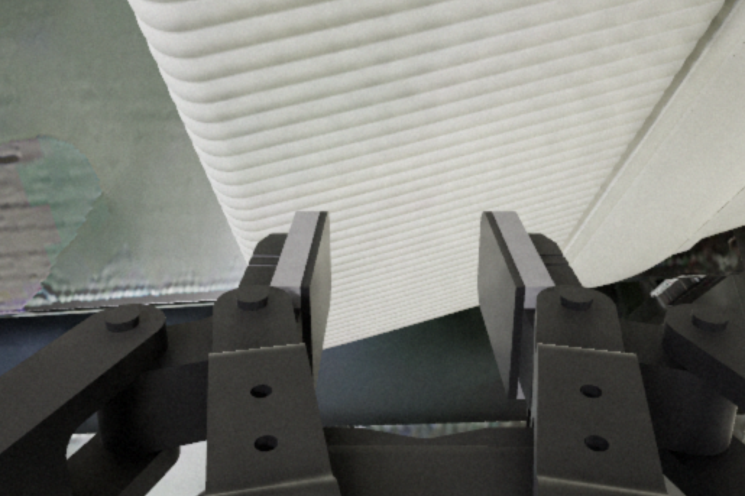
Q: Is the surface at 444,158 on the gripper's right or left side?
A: With the gripper as reference, the surface at 444,158 sits to the right.
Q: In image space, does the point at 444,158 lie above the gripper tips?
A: Yes.
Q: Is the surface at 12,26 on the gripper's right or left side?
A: With the gripper as reference, the surface at 12,26 sits to the left.
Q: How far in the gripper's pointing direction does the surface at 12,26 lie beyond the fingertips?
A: Measured along the approach axis, the fingertips are short of the surface at 12,26 by 35.5 centimetres.
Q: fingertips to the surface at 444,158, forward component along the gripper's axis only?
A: To be level with the surface at 444,158, the gripper must still advance 5.3 centimetres.
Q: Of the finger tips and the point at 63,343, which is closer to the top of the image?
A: The finger tips are nearer the top of the image than the point at 63,343.
